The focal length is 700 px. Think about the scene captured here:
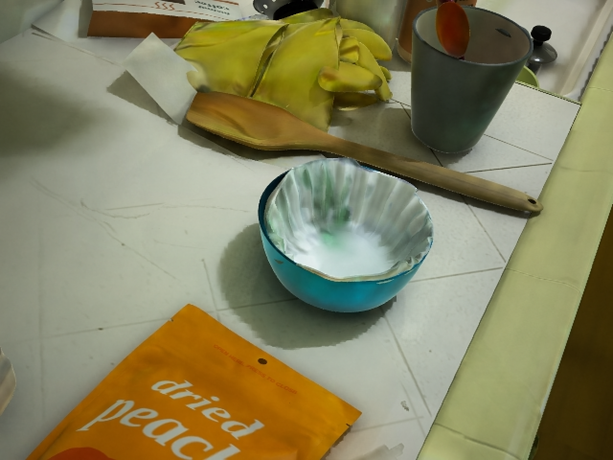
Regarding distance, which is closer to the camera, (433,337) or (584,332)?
(433,337)

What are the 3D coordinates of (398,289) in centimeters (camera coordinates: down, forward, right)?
(3.9, 45.7, 6.0)

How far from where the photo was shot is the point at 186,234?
20.03 inches

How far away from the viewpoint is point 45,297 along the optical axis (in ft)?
1.49

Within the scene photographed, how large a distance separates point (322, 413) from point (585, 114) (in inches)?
17.53

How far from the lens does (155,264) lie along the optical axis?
484 mm

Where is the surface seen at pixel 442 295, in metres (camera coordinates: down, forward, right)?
(0.046, 0.493, 0.095)

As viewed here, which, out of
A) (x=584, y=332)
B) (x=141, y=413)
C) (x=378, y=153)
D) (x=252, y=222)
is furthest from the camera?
(x=584, y=332)

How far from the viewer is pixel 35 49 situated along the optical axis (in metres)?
0.66

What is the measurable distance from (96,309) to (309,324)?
13.9 cm

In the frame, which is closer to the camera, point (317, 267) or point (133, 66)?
point (317, 267)

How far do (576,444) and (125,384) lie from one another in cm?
131.8

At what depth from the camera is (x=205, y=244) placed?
50.3 centimetres

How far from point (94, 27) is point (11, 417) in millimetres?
422

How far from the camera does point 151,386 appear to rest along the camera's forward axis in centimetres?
39.2

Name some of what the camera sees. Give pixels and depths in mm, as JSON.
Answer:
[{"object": "wooden utensil", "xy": [283, 130], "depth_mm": 590}, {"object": "white paper filters", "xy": [356, 227], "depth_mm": 517}, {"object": "grey cup", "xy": [460, 94], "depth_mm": 555}, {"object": "orange spoon", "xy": [456, 47], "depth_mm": 517}, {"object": "yellow rubber gloves", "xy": [321, 77], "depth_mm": 608}, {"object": "blue bowl", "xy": [356, 296], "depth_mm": 441}]

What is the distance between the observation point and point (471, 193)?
1.847 ft

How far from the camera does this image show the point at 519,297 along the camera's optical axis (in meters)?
0.49
